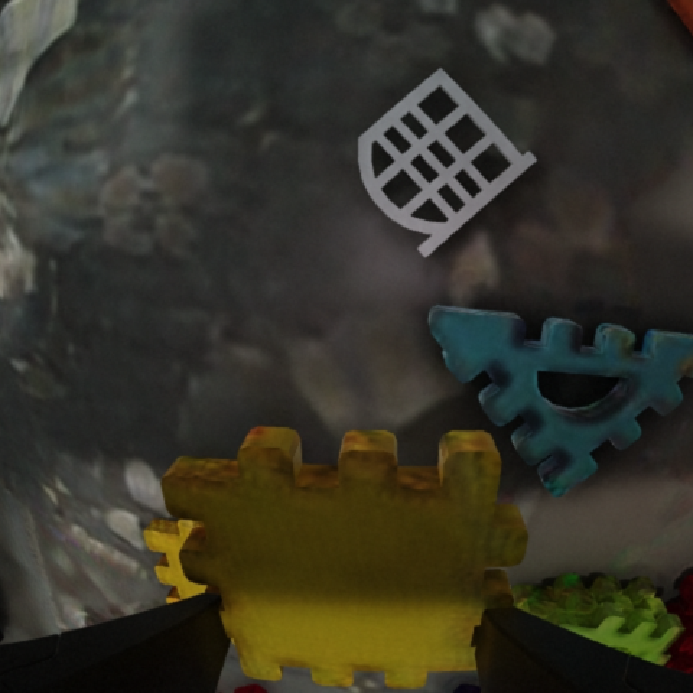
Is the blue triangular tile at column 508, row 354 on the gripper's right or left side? Right.
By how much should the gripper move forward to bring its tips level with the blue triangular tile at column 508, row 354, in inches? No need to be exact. 1in.
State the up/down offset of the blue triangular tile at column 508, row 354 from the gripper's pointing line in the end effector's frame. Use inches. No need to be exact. 2in up.
